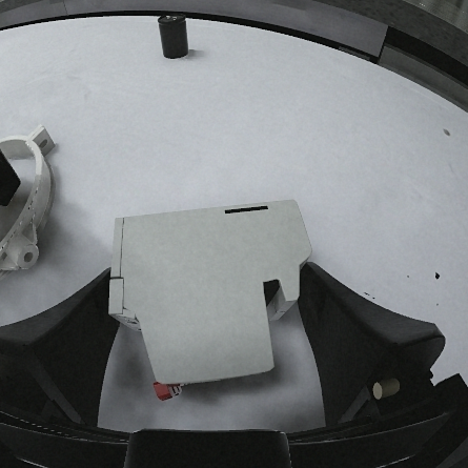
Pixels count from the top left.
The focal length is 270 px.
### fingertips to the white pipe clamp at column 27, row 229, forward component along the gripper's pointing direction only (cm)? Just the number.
2

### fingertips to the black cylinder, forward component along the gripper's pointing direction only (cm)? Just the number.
17

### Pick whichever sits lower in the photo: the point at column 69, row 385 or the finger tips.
the point at column 69, row 385

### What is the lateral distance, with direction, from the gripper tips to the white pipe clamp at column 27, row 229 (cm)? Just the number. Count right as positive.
-11

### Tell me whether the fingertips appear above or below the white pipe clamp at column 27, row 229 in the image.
below

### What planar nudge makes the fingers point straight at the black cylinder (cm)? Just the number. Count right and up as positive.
[-4, +16]

